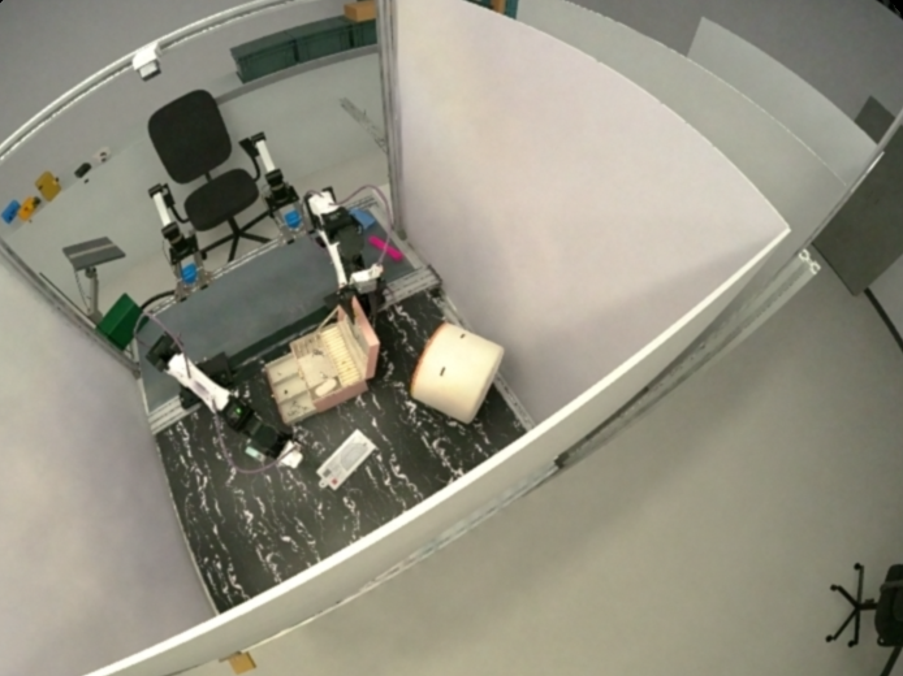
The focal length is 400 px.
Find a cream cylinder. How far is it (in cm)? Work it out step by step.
Location: (448, 358)
Edges: (436, 409), (472, 332)
Apparent span = √((472 − 436)² + (409 − 332)²) = 85 px
Real span ≈ 22.6 cm
Distance = focal length × real span / apparent span = 400 × 22.6 / 85 = 106.4 cm
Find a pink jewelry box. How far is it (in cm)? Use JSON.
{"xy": [359, 362], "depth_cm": 117.7}
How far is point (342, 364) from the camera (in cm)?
118.3
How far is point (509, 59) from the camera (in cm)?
57.4
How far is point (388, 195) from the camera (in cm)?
161.7
